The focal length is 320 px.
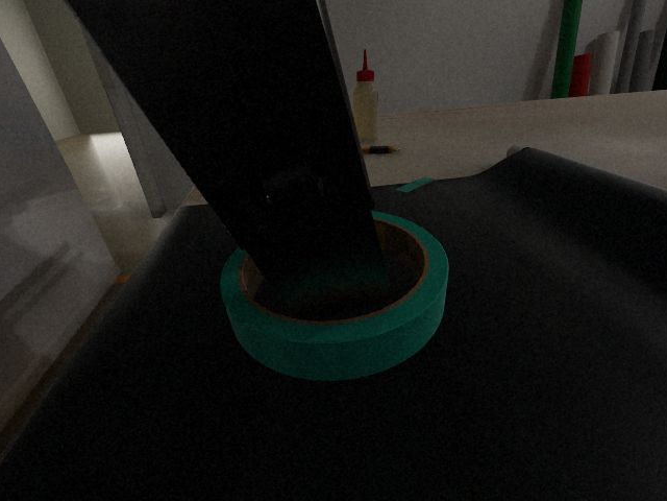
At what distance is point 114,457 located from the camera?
5.13 inches

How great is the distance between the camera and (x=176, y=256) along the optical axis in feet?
0.905

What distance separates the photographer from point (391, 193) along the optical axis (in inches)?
15.03

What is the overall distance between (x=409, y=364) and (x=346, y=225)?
11.3 centimetres

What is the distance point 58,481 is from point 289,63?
6.83 inches

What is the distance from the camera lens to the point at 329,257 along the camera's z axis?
0.278ft

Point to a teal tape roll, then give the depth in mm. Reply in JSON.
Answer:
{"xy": [293, 348], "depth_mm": 99}

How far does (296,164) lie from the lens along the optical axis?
0.072 metres

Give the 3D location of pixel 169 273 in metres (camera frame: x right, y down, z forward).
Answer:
(-0.131, 0.019, 0.251)

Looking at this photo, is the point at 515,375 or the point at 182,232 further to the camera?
the point at 182,232

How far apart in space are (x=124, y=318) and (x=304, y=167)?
0.198 meters

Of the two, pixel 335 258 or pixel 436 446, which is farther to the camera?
pixel 436 446

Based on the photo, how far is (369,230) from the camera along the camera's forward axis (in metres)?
0.079

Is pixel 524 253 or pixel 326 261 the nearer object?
pixel 326 261

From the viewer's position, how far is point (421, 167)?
47.2 cm

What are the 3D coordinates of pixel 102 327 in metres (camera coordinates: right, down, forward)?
(-0.148, 0.049, 0.200)

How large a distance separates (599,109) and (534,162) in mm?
727

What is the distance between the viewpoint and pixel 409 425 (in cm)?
13.6
